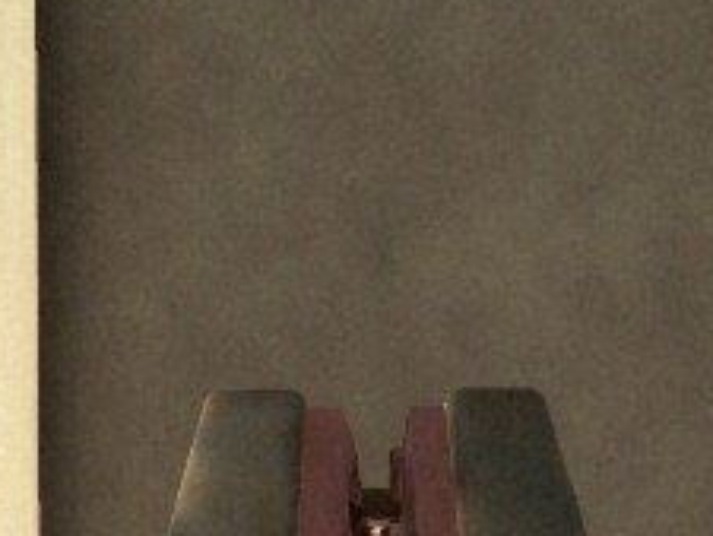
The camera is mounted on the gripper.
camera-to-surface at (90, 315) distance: 161mm
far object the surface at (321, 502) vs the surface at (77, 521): The surface at (77, 521)
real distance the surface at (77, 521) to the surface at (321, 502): 79mm
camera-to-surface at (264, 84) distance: 155mm
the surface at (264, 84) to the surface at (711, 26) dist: 36mm
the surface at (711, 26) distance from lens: 153mm
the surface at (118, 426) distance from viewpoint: 165mm
